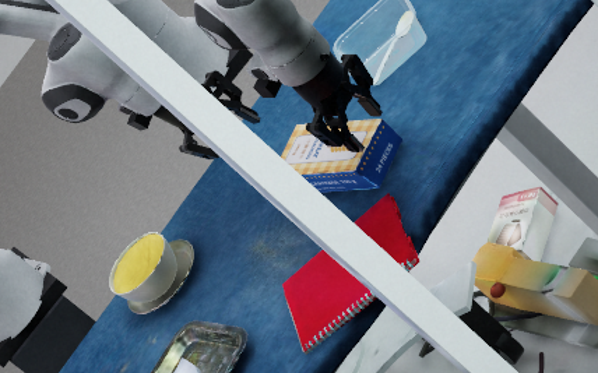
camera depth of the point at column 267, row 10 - 354 cm.
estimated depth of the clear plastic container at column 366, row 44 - 403 cm.
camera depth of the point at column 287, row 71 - 361 cm.
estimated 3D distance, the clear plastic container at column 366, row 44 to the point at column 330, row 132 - 39 cm.
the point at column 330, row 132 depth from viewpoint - 368 cm.
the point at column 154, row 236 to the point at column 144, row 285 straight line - 10 cm.
